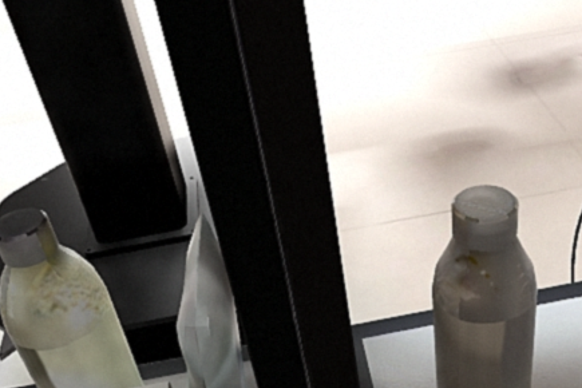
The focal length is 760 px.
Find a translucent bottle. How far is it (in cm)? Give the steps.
Location: (501, 349)
Edges: (433, 320), (534, 320)
Apparent size = 534 - 433 = 101 px
Physical size ≈ 7.9 cm
Depth = focal length * physical size / apparent size = 760 * 7.9 / 101 = 59.4 cm
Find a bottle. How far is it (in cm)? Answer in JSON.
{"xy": [54, 305], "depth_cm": 57.7}
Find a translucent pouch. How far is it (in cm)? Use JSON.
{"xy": [224, 364], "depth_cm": 61.5}
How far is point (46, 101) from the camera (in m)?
1.03
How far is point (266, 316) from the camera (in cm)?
39.6
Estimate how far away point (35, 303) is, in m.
0.57
